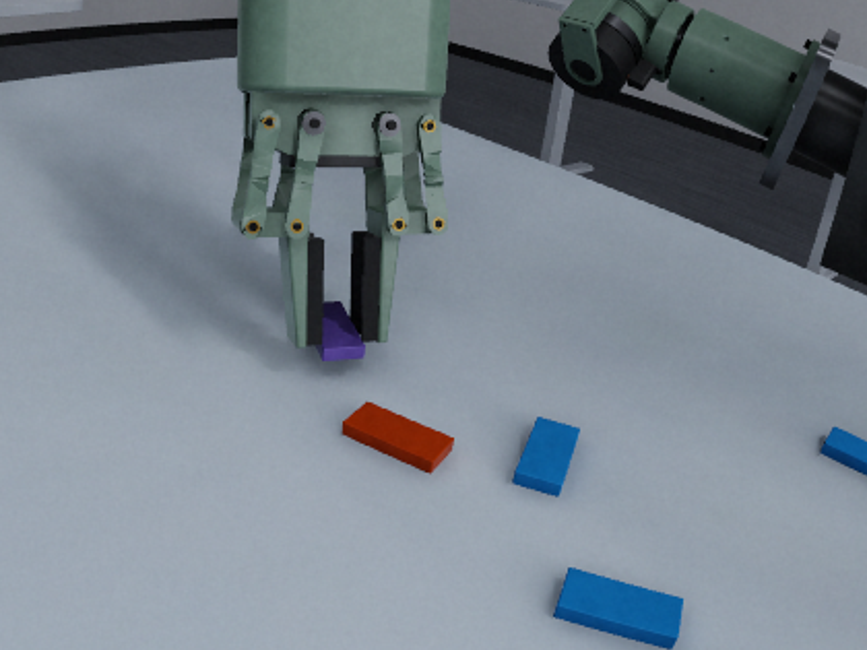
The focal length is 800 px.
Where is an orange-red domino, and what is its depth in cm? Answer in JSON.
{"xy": [399, 428], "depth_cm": 33.5}
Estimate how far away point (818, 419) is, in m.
0.383
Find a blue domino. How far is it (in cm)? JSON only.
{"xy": [618, 601], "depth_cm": 25.2}
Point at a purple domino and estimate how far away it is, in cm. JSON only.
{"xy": [335, 337], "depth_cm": 37.2}
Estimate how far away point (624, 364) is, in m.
0.420
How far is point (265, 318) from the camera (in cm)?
42.1
